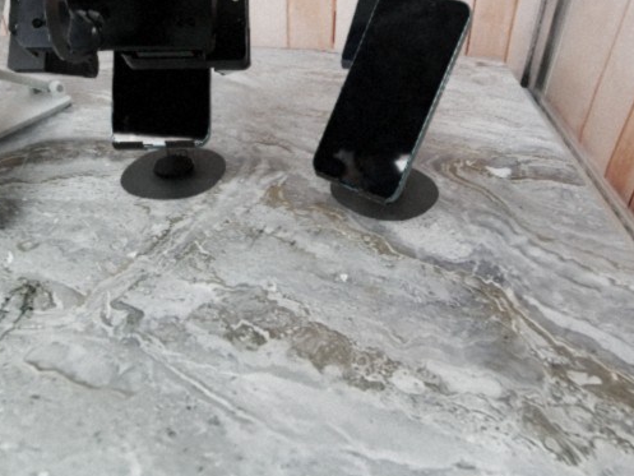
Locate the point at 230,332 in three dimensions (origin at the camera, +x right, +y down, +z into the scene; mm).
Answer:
(-49, 51, 284)

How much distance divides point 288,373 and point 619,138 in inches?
16.71

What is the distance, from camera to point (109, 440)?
0.237 m

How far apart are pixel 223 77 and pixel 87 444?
0.455 metres

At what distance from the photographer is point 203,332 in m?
0.284

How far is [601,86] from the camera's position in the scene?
515mm

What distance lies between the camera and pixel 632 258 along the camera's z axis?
13.19 inches

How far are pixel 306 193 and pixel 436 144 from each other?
148mm

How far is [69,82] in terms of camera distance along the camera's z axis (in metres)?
0.565

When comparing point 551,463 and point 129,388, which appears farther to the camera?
point 129,388

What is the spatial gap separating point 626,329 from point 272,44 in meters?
0.565

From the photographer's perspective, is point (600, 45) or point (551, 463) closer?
point (551, 463)

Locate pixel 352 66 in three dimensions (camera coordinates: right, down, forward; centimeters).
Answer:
(2.6, -12.7, 34.5)

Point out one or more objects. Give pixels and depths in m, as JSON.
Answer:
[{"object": "white phone stand", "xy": [12, 114], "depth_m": 0.476}, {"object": "dark phone stand", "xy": [200, 166], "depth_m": 0.418}, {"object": "black phone", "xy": [365, 126], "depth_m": 0.340}]

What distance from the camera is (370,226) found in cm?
35.9

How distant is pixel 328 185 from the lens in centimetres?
40.0

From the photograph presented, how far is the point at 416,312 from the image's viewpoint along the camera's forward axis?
0.975 feet

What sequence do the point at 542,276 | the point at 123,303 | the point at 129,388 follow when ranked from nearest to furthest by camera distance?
1. the point at 129,388
2. the point at 123,303
3. the point at 542,276
